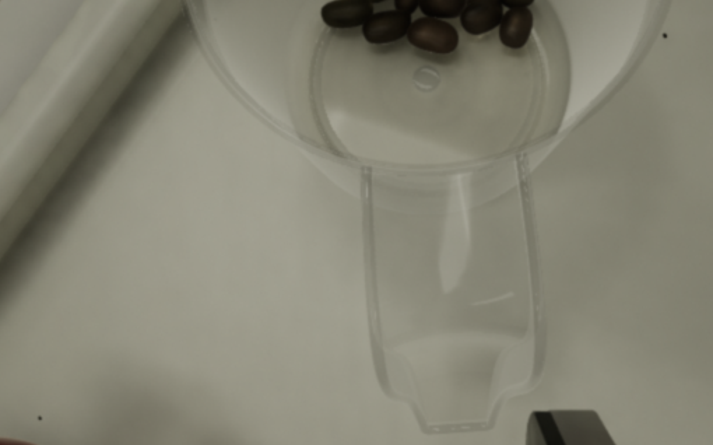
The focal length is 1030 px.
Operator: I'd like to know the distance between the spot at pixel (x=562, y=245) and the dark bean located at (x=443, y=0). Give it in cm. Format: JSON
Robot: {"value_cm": 6.3}
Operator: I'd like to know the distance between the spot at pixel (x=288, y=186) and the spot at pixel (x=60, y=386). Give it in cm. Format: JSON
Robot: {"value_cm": 7.1}
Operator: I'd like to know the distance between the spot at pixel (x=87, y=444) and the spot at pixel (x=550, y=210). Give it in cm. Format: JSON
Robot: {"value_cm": 12.0}
